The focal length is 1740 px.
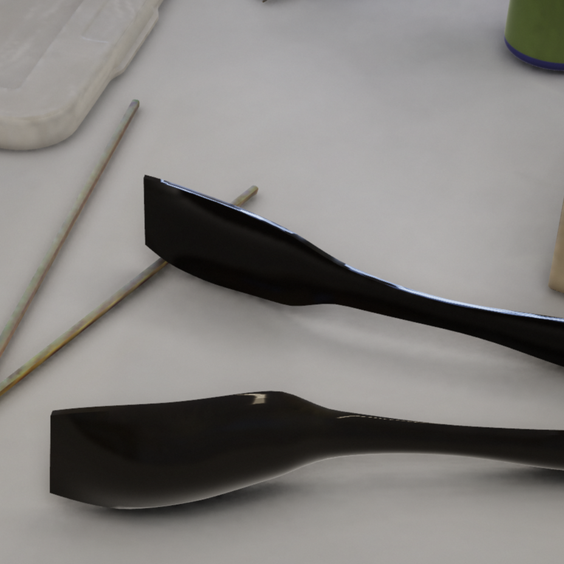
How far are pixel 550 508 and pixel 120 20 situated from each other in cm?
35.7

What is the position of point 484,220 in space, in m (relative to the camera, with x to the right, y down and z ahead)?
(0.086, -0.026, 0.745)

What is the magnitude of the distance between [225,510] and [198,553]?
0.074 feet

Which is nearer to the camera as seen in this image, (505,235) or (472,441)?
(472,441)

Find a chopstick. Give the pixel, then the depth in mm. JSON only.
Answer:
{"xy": [64, 228], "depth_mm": 716}

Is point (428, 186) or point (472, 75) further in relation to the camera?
point (472, 75)

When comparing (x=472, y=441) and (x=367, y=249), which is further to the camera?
(x=367, y=249)

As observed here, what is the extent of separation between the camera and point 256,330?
67.6 centimetres

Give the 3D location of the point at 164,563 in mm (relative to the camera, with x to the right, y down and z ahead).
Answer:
(-39, 93, 573)

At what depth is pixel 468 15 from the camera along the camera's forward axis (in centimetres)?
89.4

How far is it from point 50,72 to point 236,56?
0.100 metres

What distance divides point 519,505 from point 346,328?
11.2 cm

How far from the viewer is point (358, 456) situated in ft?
2.035

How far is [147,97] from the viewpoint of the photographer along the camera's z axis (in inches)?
31.99

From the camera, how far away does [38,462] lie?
0.609 metres

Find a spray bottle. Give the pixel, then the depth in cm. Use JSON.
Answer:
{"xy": [546, 17], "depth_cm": 83.3}

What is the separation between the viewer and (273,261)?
68.5 centimetres

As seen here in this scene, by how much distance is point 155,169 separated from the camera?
2.505 ft

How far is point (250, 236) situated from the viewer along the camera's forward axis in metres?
0.683
